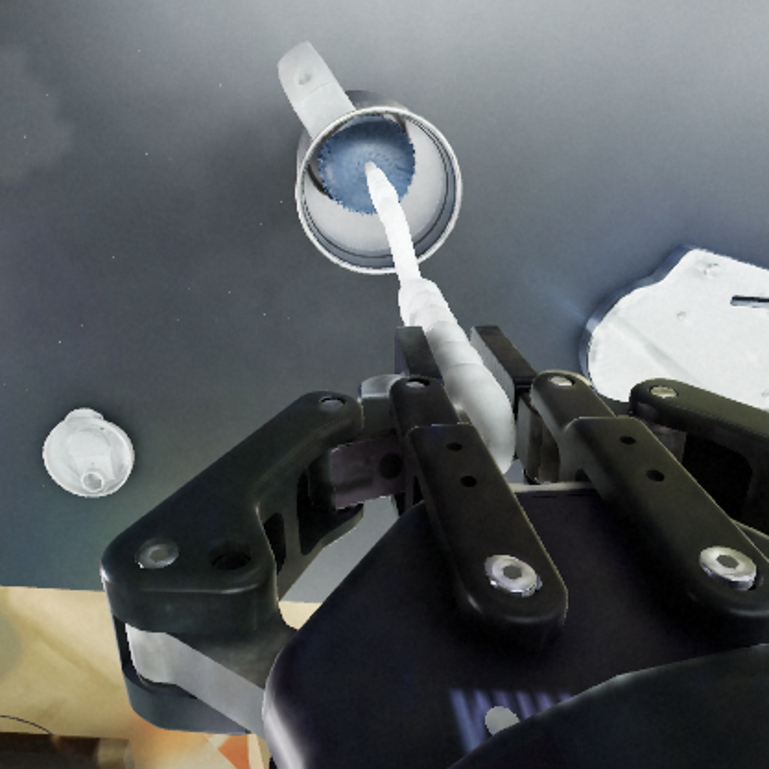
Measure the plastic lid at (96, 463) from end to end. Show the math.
Actual span ≈ 9.0 cm
Edges: (57, 424), (119, 486)
Span in pixels = √((119 − 57)² + (486 − 424)²) = 88 px
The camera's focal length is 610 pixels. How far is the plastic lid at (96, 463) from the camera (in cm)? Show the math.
Depth = focal length × actual span / span in pixels = 610 × 9.0 / 88 = 62.4 cm
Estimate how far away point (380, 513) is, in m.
0.656
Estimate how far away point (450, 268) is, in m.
0.558
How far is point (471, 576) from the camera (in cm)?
7.2
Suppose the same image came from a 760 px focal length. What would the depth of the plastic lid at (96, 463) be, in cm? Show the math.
Depth = focal length × actual span / span in pixels = 760 × 9.0 / 88 = 77.7 cm
